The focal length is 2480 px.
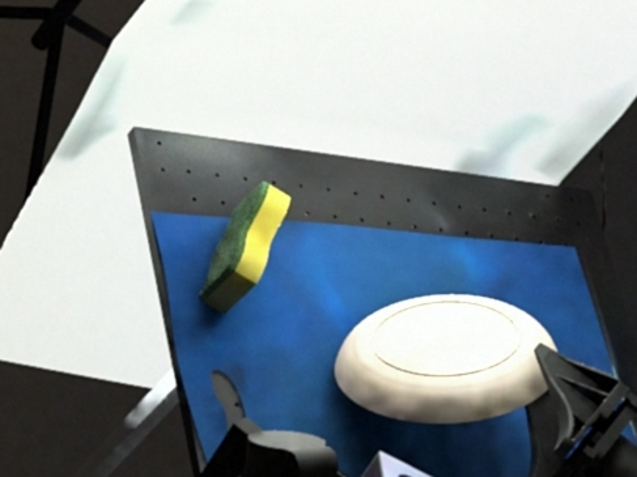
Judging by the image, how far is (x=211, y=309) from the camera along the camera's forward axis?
2.173 m

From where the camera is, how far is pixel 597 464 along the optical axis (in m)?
2.064

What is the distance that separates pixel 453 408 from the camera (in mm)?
2101

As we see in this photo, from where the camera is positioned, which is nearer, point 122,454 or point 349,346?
point 349,346

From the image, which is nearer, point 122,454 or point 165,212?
point 165,212

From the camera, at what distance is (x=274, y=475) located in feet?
5.872

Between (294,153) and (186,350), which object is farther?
(294,153)

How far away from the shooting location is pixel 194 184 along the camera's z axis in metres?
2.245

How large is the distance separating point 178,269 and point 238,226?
66mm

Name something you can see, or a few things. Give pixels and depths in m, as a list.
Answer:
- white plate [485,367]: 2.126 m

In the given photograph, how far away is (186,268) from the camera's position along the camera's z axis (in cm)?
218.3

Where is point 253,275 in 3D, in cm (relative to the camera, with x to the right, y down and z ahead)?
(-5.6, 3.1, 212.7)

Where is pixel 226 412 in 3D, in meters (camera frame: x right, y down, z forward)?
(-0.078, 0.149, 2.124)

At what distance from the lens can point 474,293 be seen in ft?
7.706

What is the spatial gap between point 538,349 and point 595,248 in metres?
0.374

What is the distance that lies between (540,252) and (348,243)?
0.227m

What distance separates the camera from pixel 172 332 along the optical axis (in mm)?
2143

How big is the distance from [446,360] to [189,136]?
1.082 feet
